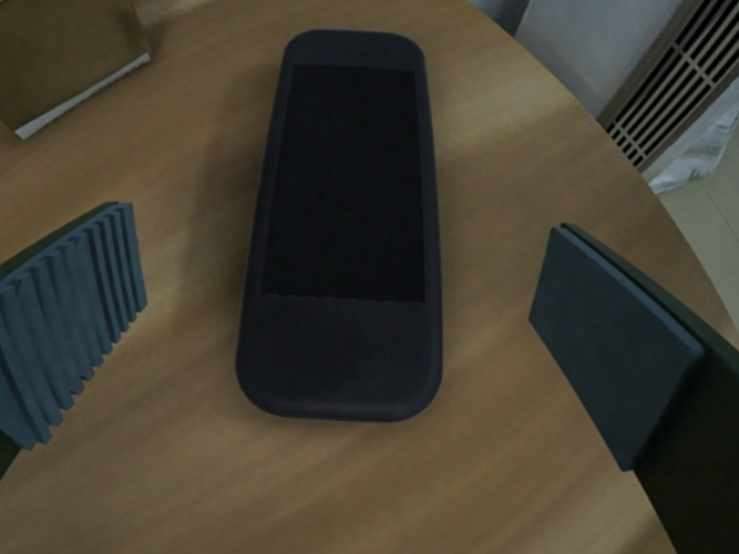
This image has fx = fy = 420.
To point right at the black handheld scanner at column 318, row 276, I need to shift 0.6 centimeters left and 1.9 centimeters down.
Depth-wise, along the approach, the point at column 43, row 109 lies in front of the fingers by 10.8 centimeters.
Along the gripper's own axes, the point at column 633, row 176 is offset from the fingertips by 14.6 centimeters right, 0.6 centimeters up and 10.0 centimeters forward.
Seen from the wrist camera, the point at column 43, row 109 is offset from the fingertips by 15.4 centimeters left.
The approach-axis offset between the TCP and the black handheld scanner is 3.4 centimeters.
